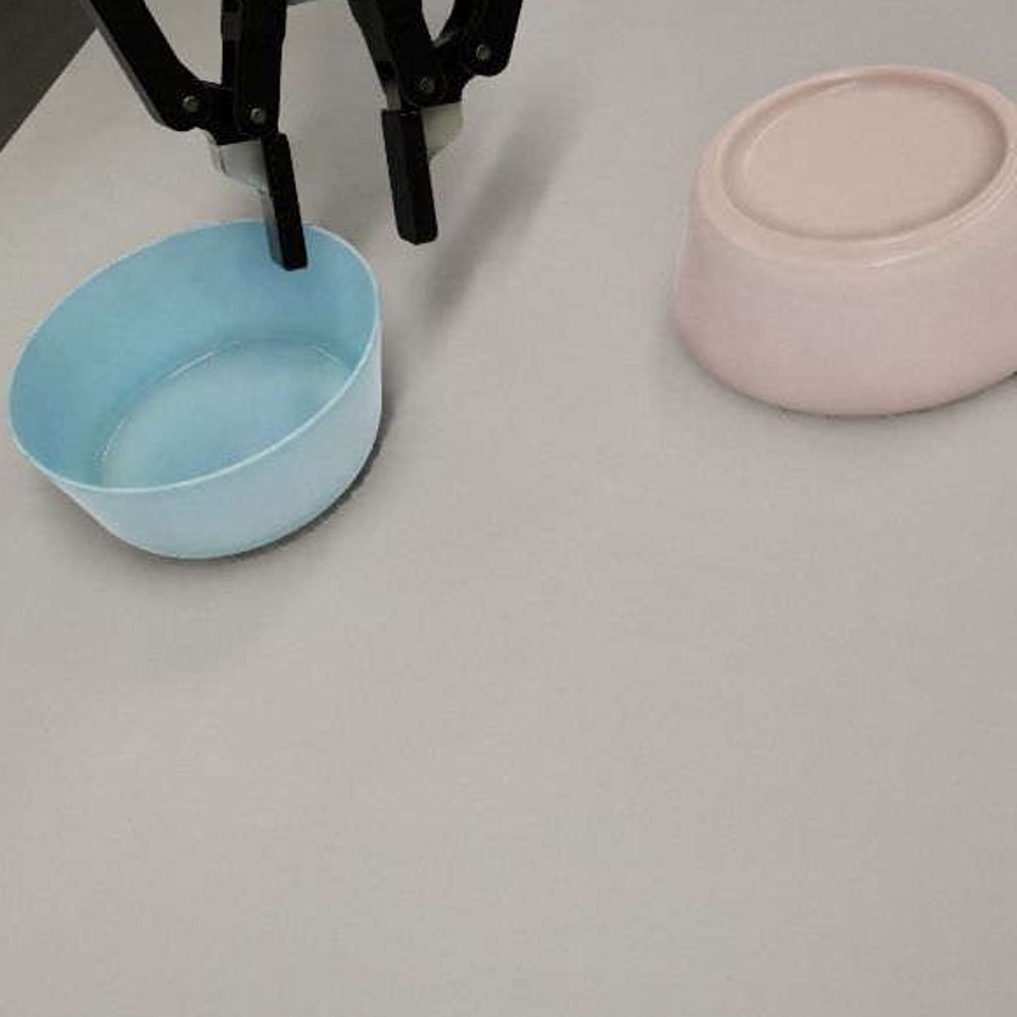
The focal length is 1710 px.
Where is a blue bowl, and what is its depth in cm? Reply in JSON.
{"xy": [154, 398], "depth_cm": 57.0}
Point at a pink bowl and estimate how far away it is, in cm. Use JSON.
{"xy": [785, 221], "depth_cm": 48.0}
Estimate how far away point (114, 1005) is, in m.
0.421
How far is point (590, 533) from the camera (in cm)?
48.4
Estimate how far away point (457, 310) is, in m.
0.567
